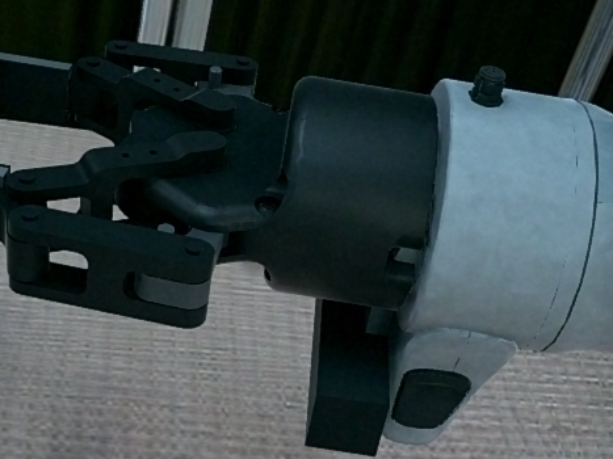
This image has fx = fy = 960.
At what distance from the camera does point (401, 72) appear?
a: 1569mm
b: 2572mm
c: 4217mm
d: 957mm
d
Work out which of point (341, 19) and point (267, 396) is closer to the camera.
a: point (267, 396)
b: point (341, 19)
a
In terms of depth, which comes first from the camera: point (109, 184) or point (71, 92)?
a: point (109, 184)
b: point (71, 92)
a
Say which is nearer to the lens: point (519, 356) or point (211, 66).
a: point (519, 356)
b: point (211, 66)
b
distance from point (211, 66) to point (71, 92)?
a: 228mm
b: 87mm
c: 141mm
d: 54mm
d
